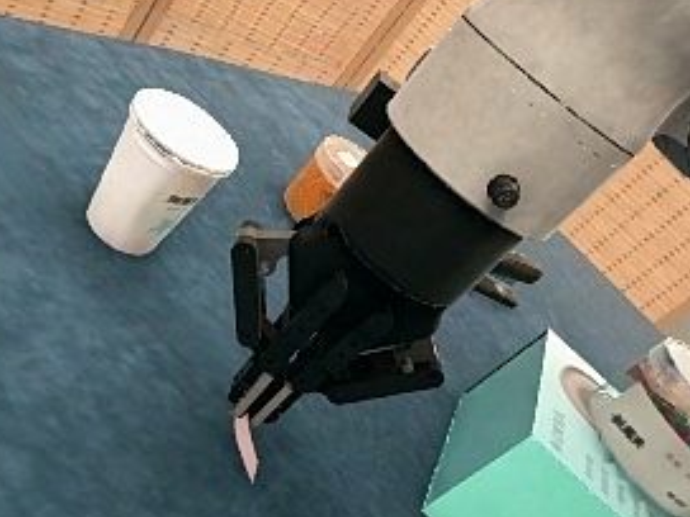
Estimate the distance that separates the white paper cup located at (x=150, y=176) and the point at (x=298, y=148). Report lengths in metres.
~0.368 m

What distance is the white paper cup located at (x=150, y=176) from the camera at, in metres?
Looks like 0.396 m.

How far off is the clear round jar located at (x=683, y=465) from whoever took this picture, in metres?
Close to 0.436 m.

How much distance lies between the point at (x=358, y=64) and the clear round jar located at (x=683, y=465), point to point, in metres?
Close to 1.331 m.

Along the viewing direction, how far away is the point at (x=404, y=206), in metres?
Somewhere near 0.282 m.

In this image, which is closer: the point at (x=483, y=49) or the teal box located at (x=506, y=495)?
The point at (x=483, y=49) is closer to the camera.

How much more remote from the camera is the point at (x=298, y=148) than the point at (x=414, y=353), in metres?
Approximately 0.404 m.

